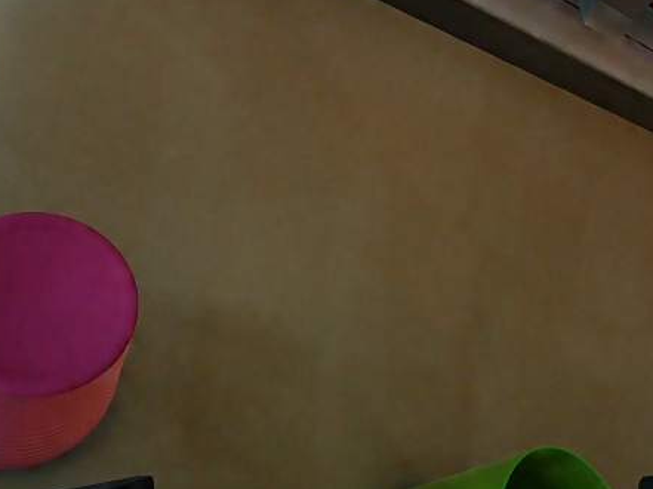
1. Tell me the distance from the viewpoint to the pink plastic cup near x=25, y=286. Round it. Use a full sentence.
The pink plastic cup near x=25, y=286 lies at roughly 14 cm from the camera.
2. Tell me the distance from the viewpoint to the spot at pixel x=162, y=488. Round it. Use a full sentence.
The spot at pixel x=162, y=488 lies at roughly 22 cm from the camera.
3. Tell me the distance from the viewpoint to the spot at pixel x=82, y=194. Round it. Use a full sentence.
The spot at pixel x=82, y=194 lies at roughly 25 cm from the camera.
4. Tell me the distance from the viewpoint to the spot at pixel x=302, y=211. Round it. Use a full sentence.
The spot at pixel x=302, y=211 lies at roughly 32 cm from the camera.
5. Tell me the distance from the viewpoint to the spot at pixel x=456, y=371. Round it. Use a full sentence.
The spot at pixel x=456, y=371 lies at roughly 33 cm from the camera.
